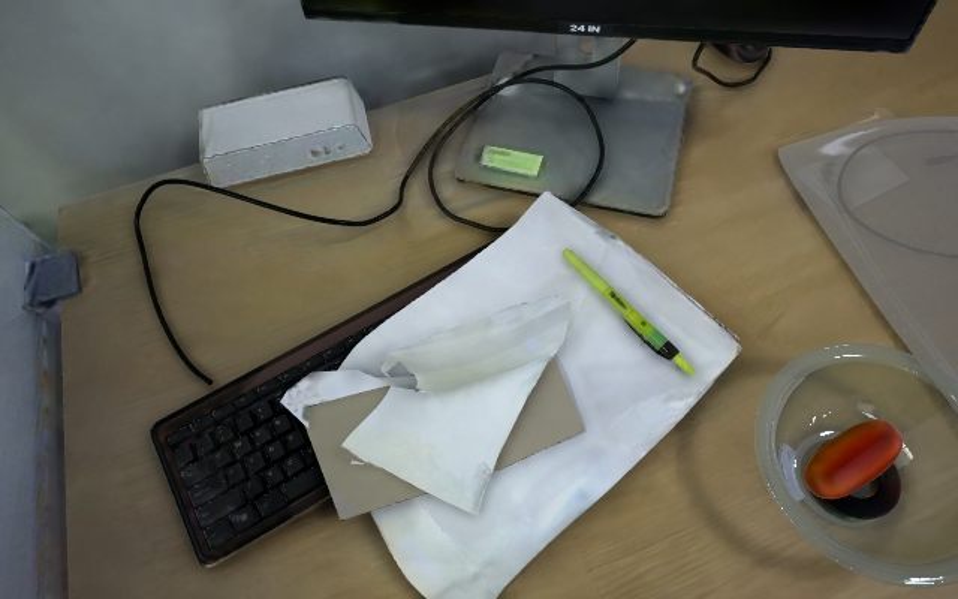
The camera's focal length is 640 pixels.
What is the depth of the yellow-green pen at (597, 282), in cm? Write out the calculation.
Real span: about 8.3 cm
Edge pixels: (563, 250), (629, 312)
Apparent span = sqrt((629 - 563)^2 + (312 - 250)^2) = 91 px
Depth = focal length * real span / apparent span = 640 * 8.3 / 91 = 58.4 cm
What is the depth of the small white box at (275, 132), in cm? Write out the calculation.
Real span: about 18.4 cm
Edge pixels: (199, 150), (364, 112)
Apparent span = sqrt((364 - 199)^2 + (150 - 112)^2) = 169 px
Depth = focal length * real span / apparent span = 640 * 18.4 / 169 = 69.7 cm
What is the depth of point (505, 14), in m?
0.57
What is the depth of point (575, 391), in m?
0.55
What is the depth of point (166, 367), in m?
0.64
